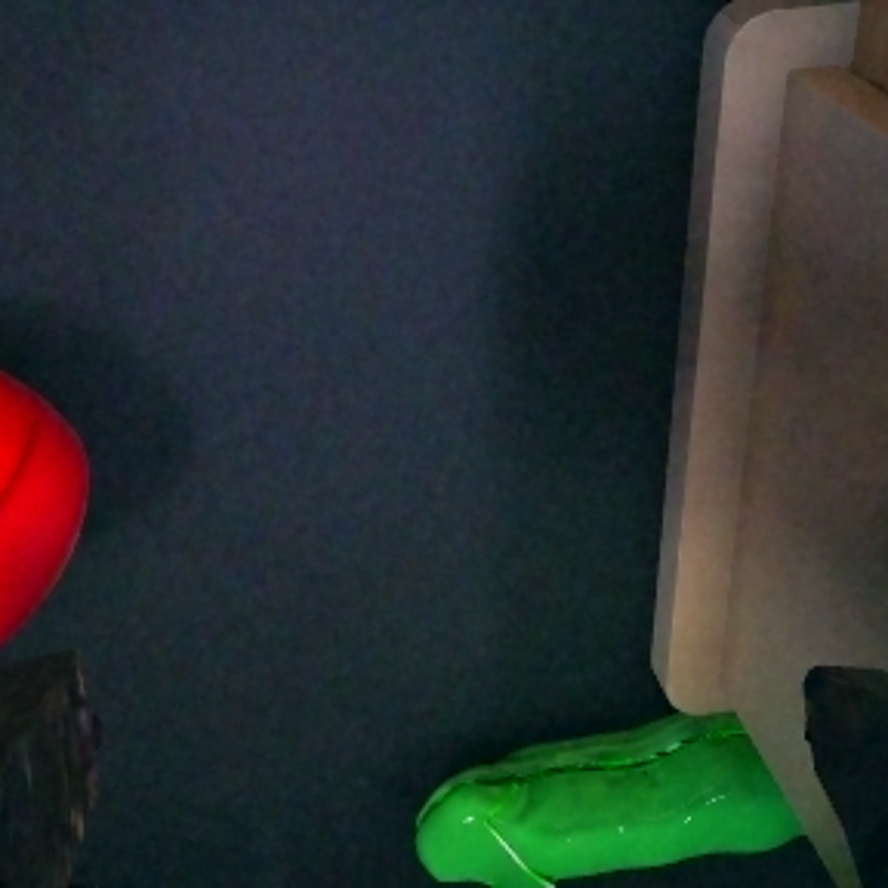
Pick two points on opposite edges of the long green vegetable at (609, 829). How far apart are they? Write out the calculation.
Physical size ~ 2.1 cm
Edge pixels: (599, 771), (616, 869)
Size in the image = sqrt((616 - 599)**2 + (869 - 771)**2) = 99 px
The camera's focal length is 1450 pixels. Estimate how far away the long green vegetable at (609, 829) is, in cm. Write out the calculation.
Distance = focal length * physical size / size in the image = 1450 * 2.1 / 99 = 30.8 cm
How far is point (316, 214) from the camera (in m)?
0.254
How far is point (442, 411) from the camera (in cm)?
27.8
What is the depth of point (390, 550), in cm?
29.3
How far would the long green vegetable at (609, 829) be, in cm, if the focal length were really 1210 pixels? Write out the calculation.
Distance = focal length * physical size / size in the image = 1210 * 2.1 / 99 = 25.7 cm
